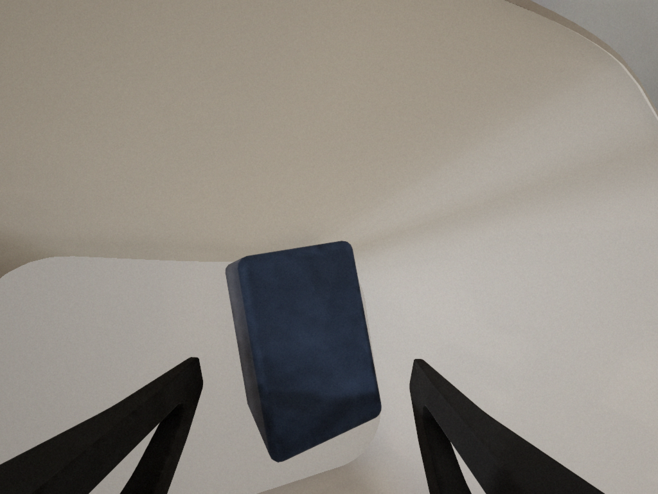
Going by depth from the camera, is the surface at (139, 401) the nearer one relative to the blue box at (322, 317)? yep
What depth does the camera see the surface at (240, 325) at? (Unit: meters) Maybe 0.116 m.
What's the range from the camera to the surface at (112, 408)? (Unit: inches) I'd estimate 2.9 in.
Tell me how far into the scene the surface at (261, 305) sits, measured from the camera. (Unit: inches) I'd estimate 3.9 in.
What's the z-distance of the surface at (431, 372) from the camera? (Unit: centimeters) The surface at (431, 372) sits about 9.4 cm away.
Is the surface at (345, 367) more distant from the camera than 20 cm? nope
